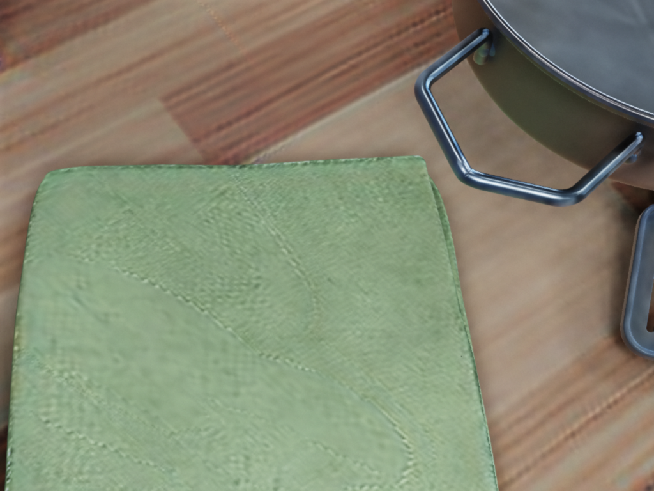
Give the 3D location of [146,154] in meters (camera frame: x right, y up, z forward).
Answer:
(-0.048, 0.024, 0.261)

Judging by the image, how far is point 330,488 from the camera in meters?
0.21

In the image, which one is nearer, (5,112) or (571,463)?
(571,463)

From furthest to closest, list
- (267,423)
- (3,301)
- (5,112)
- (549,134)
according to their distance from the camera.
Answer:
(5,112) → (3,301) → (267,423) → (549,134)

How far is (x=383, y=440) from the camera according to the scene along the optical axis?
21.7 centimetres

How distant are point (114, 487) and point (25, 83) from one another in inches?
4.69

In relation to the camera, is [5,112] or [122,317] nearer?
[122,317]

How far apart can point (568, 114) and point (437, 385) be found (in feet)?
0.23

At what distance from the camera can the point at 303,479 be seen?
212 mm

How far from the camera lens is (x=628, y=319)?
0.758 ft

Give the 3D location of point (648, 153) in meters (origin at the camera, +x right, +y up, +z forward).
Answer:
(0.059, 0.017, 0.182)

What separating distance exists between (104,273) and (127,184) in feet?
0.08

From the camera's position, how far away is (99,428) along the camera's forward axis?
0.22 m

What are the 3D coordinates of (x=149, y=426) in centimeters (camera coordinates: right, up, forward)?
(-3.9, -3.9, 21.6)

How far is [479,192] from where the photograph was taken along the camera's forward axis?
0.854 ft

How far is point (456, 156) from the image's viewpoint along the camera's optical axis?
0.550 ft

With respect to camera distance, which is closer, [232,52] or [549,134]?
[549,134]

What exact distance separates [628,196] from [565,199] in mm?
104

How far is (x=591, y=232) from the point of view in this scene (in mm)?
256

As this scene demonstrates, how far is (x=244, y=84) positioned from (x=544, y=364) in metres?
0.11

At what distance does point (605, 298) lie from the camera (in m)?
0.25

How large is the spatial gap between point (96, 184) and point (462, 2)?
0.10 meters

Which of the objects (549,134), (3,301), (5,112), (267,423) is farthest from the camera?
(5,112)
